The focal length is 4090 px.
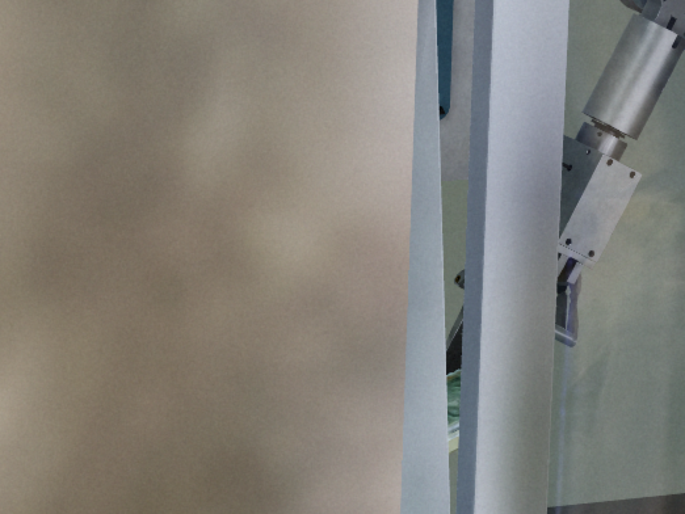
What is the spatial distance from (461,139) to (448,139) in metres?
0.01

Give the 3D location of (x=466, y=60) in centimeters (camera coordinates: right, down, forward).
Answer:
(10.3, -16.3, 339.6)

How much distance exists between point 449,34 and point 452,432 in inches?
18.45

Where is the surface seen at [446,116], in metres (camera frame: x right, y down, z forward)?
(0.087, -0.117, 3.401)

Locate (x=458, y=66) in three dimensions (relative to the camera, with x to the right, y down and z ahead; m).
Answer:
(0.096, -0.158, 3.394)

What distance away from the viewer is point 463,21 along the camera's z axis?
3386 millimetres

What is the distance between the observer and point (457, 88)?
3398mm

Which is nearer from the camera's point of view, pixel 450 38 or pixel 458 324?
pixel 458 324

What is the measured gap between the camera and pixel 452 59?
3390mm

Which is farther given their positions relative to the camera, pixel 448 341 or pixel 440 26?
pixel 440 26

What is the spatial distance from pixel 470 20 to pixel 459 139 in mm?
101

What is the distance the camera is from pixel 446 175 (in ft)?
11.20

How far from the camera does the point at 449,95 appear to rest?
3.39m

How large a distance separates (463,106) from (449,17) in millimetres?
79

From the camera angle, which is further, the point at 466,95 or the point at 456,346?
the point at 466,95

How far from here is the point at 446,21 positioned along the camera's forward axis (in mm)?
3376

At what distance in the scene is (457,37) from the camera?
11.113 feet

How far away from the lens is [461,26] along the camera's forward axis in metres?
3.39

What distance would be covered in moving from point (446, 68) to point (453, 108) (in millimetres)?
36

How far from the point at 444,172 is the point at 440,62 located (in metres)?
0.10

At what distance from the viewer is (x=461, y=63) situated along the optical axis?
11.136 feet
